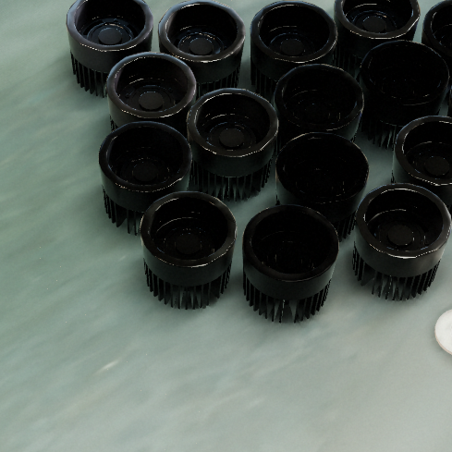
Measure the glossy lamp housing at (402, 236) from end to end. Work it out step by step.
Real size ≈ 7.0 cm
Edge pixels: (398, 293), (406, 183)
Size in the image = √((406 - 398)² + (293 - 183)²) = 110 px
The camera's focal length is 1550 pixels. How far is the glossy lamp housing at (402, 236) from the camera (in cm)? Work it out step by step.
Depth = focal length × real size / size in the image = 1550 × 7.0 / 110 = 98.6 cm
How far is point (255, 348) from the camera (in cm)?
95.8
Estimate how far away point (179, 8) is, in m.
1.055
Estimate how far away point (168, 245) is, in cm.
96.2
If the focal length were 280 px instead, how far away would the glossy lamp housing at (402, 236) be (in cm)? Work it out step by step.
Depth = focal length × real size / size in the image = 280 × 7.0 / 110 = 17.8 cm
